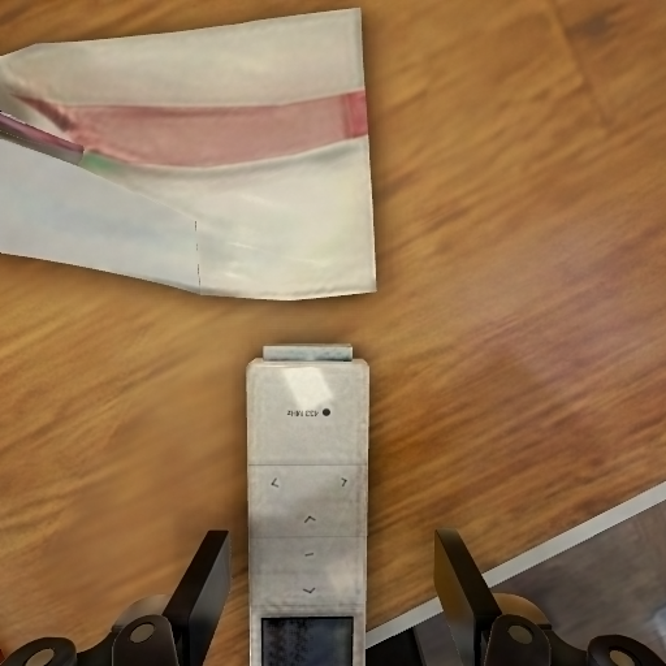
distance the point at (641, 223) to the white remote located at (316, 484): 0.161 m.
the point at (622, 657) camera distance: 0.076 m.
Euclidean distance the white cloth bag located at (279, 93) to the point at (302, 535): 0.160 m.
